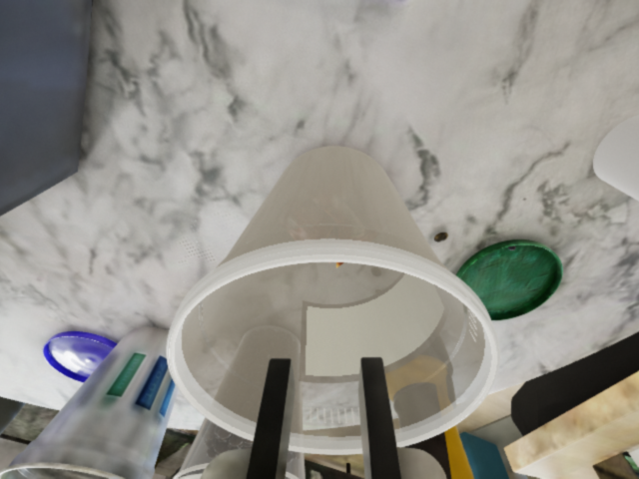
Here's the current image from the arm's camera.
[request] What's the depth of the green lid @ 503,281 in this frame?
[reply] 0.255 m
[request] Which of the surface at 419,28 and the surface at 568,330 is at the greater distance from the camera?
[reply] the surface at 568,330
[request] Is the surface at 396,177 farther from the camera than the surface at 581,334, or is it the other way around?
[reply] the surface at 581,334
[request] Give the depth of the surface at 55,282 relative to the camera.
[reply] 0.284 m
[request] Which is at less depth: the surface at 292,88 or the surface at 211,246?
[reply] the surface at 292,88
